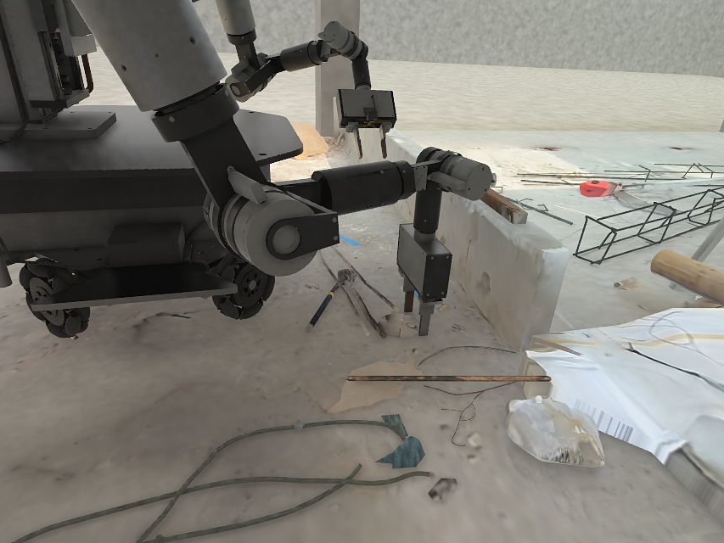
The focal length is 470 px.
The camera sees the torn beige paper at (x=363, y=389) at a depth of 721 millimetres.
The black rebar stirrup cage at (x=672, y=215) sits 1221 millimetres from the camera.
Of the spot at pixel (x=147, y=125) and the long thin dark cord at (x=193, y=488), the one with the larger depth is the spot at pixel (x=147, y=125).
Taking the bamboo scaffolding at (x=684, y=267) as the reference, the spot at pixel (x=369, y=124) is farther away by 311 millimetres.
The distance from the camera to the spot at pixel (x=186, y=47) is 393 millimetres.
